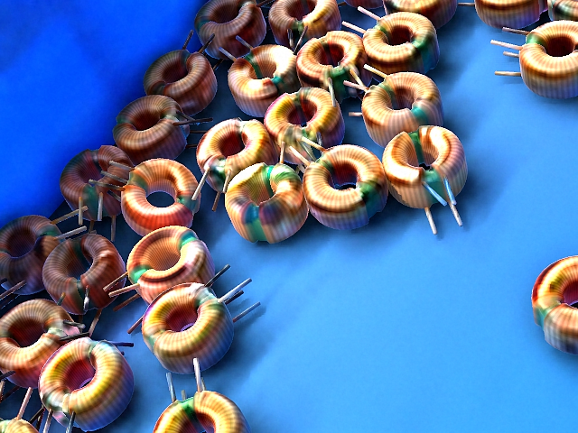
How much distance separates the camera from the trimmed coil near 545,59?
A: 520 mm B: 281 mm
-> B: 281 mm
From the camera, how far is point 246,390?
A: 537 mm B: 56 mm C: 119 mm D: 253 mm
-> D: 253 mm
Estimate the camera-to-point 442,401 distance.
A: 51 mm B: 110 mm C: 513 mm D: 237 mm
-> D: 237 mm
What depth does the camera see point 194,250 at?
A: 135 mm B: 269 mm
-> B: 269 mm
